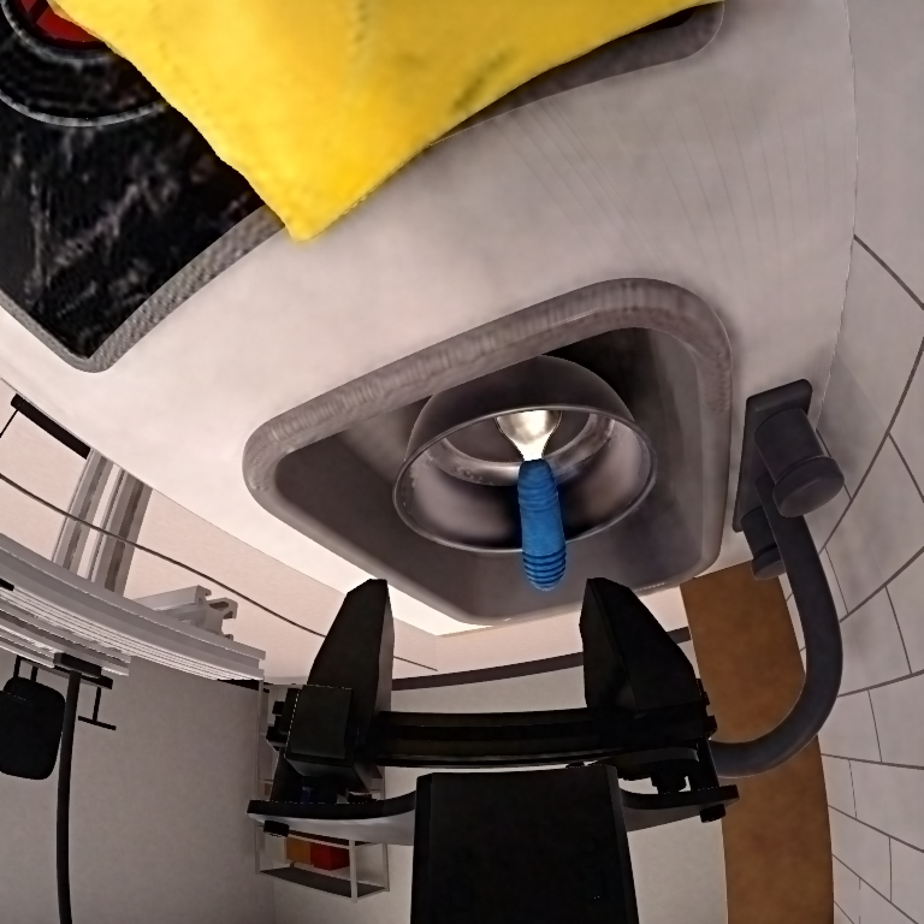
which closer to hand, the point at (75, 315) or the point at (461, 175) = point at (461, 175)
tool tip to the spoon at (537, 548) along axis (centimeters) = 8.6
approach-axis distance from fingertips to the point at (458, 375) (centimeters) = 3.4
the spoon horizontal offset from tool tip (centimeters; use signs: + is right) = 3.0
